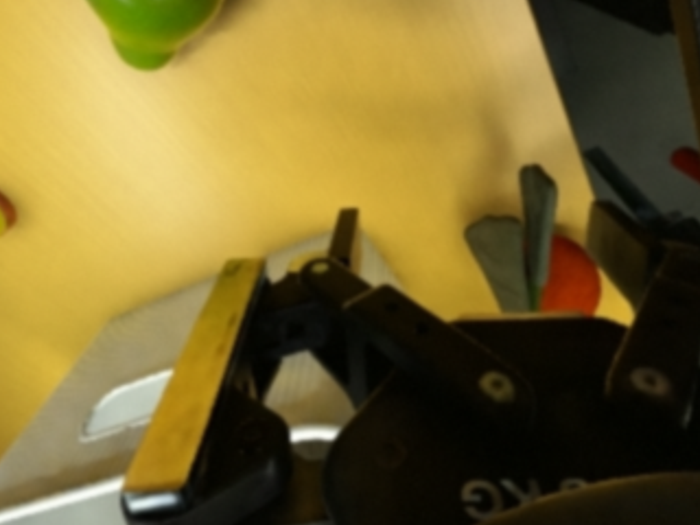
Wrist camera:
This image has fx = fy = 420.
Input: Out of the surface at <423, 471> and the surface at <44, 82>, which one is the farther away?
(a) the surface at <423, 471>
(b) the surface at <44, 82>
Output: b
Input: in the picture how much farther away the surface at <202, 53> is than the surface at <278, 506>
(a) 169 mm
(b) 360 mm
(c) 764 mm
(d) 1622 mm
Output: a
Input: Quick check: how far is the surface at <278, 506> from the surface at <1, 307>?
(a) 800 mm
(b) 469 mm
(c) 275 mm
Output: b
Input: distance from camera to the surface at <12, 386>?
(a) 134 mm
(b) 336 mm
(c) 531 mm
(d) 212 mm
Output: c
Input: Please compute the straight-line distance between the surface at <423, 471> and the surface at <202, 53>.
(a) 423 mm
(b) 262 mm
Output: b
Input: How far away from the viewer does the surface at <1, 307> sit?
(a) 440 mm
(b) 206 mm
(c) 45 mm
(d) 97 mm
Output: a
Input: Judging from the image, how far is the surface at <12, 386> from the surface at <44, 82>?
(a) 263 mm
(b) 546 mm
(c) 379 mm
Output: c
Input: Guess how far the surface at <589, 302> is from the lens.
(a) 150 mm
(b) 281 mm
Output: b
